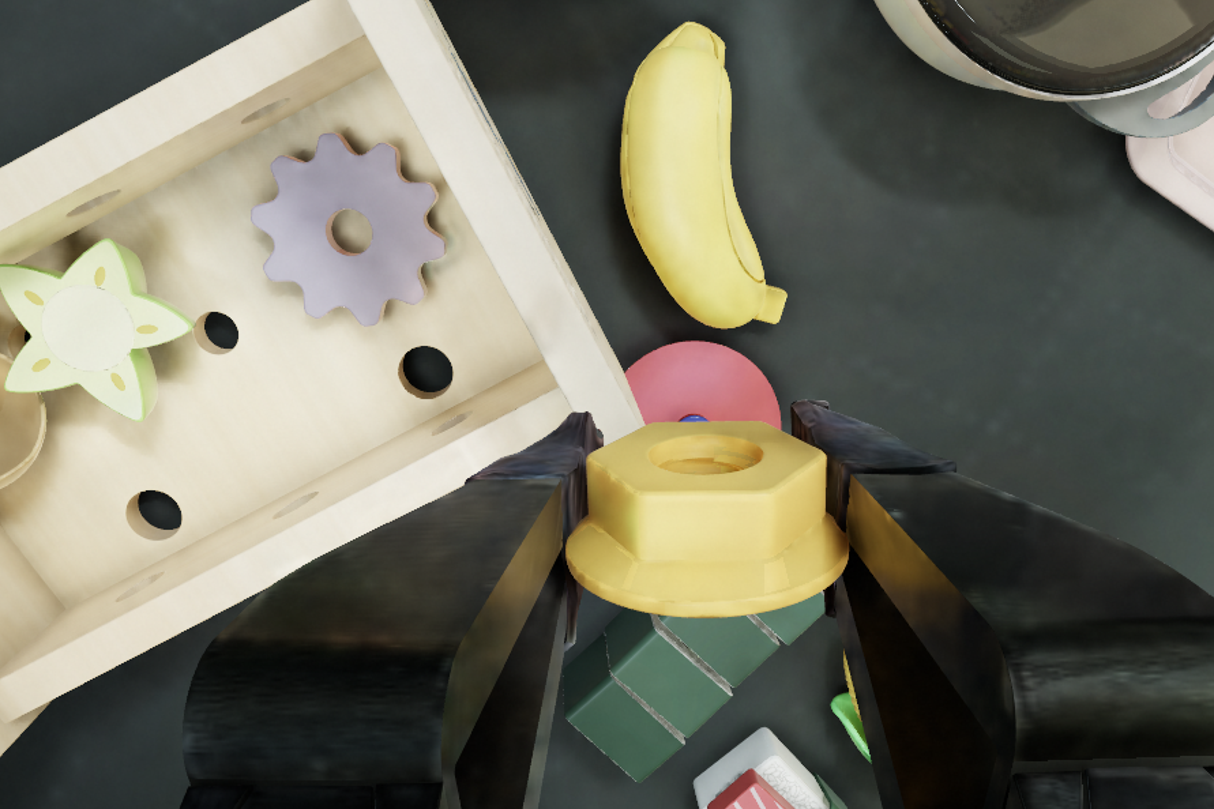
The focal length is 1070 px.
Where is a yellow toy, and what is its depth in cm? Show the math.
Location: (751, 530)
Edges: (582, 519), (835, 519)
Size in the image = 835 - 582 = 253 px
Real size ≈ 3.0 cm
Depth = focal length · real size / size in the image = 1070 · 3.0 / 253 = 12.7 cm
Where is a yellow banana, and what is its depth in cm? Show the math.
Location: (695, 199)
Edges: (655, 46), (725, 328)
Size in the image = √((725 - 655)² + (328 - 46)²) = 291 px
Real size ≈ 8.2 cm
Depth = focal length · real size / size in the image = 1070 · 8.2 / 291 = 30.2 cm
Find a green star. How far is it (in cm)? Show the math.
Location: (78, 328)
Edges: (74, 383), (108, 238)
Size in the image = √((108 - 74)² + (383 - 238)²) = 149 px
Real size ≈ 4.1 cm
Depth = focal length · real size / size in the image = 1070 · 4.1 / 149 = 29.4 cm
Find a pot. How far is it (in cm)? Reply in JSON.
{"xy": [1124, 105], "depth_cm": 29.9}
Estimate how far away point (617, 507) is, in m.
0.121
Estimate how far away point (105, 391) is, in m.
0.294
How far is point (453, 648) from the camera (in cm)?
8.2
